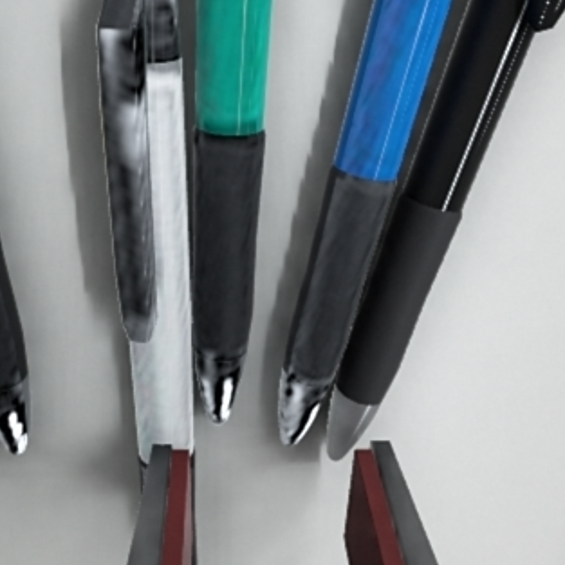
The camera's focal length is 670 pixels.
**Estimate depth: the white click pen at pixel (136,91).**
Around 8.4 cm

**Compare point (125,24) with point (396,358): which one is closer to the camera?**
Point (125,24)

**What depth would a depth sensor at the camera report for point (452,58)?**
Around 10.3 cm

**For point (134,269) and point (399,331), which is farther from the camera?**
Point (399,331)

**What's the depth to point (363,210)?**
Around 10.5 cm

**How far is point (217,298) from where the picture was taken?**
Around 10.6 cm

